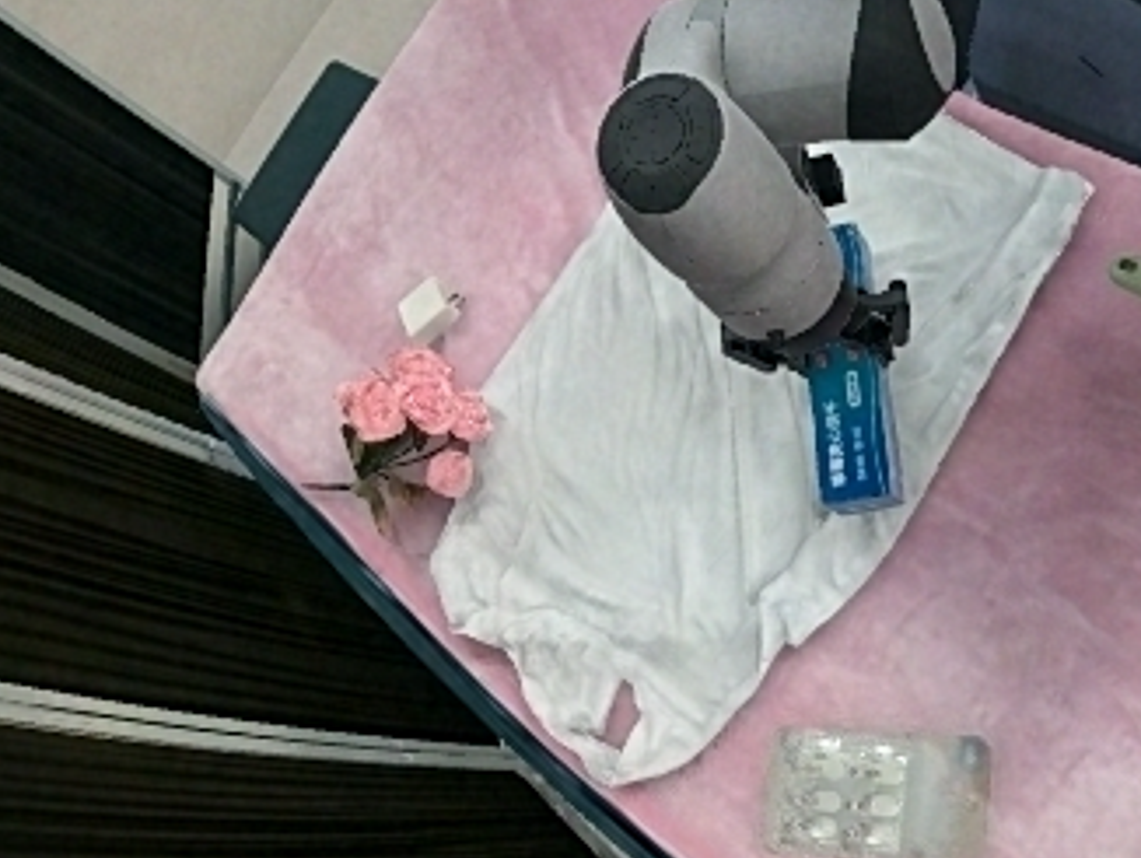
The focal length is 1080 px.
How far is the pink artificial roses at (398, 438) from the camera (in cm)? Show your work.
Physical size ≈ 15.3 cm
Endpoints: (334, 396), (471, 486)
Size in pixels = √((471 − 334)² + (486 − 396)²) = 164 px
Distance from the camera = focal length × physical size / size in pixels = 1080 × 15.3 / 164 = 100.8 cm
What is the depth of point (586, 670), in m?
0.883
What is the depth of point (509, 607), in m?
0.925
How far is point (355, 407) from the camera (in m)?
0.943
